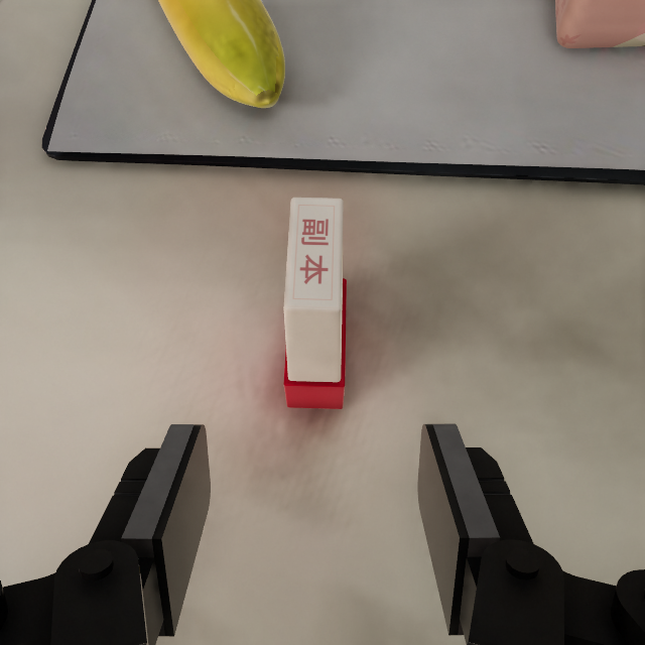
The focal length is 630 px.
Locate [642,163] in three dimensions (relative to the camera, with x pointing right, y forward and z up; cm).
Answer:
(12.0, 23.6, 6.0)

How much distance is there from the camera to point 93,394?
203 millimetres

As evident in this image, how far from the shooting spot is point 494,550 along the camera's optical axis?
0.321ft

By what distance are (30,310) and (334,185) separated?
0.12 m

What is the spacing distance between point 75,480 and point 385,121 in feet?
0.56

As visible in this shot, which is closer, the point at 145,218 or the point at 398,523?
the point at 398,523

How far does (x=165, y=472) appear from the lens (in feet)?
0.39

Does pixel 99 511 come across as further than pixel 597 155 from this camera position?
No

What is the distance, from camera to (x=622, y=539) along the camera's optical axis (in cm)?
18.3

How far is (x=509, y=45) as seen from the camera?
0.876 feet

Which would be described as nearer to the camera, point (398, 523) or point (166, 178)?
point (398, 523)

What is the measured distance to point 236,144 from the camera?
24.4cm

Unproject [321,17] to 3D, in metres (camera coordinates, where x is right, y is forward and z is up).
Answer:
(0.000, 0.277, 0.135)

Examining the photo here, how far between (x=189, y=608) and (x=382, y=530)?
0.06 m

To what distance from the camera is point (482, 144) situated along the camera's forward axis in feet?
0.79

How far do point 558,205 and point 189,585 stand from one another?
0.18m

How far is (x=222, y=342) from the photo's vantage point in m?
0.21
